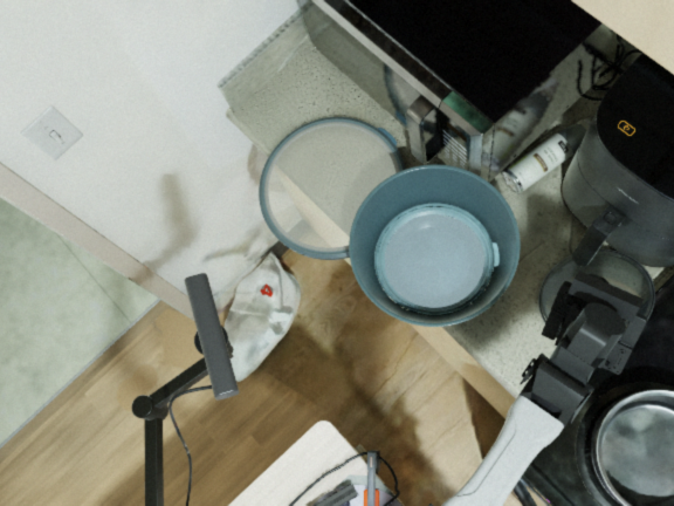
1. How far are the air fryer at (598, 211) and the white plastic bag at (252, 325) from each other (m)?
Around 1.13 metres, point to point.
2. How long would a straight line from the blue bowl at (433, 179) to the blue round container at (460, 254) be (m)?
0.15 metres
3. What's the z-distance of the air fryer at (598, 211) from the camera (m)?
Depth: 1.34 metres.
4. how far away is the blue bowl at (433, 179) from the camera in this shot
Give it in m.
Around 1.42 metres.
